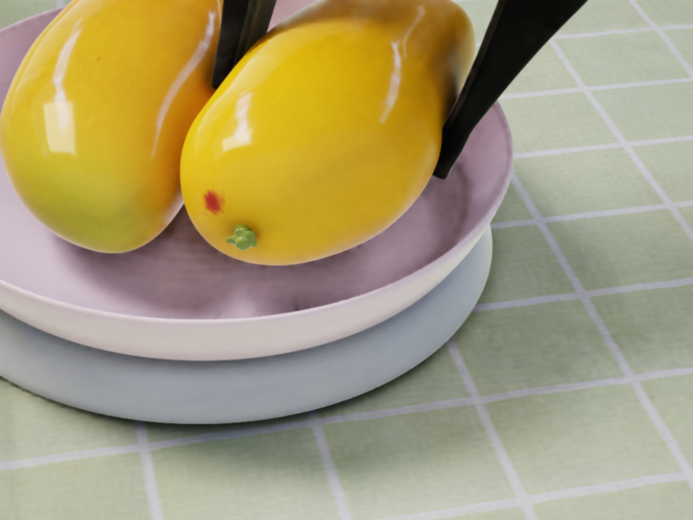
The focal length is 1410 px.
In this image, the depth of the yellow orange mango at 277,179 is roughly 35.4 cm.
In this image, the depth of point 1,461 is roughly 37.4 cm.
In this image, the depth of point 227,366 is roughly 38.3 cm.
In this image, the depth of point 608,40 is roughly 57.3 cm.
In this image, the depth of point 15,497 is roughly 36.5 cm.
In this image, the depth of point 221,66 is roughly 39.7 cm.
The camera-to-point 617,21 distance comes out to 58.7 cm.
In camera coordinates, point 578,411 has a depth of 40.1 cm.
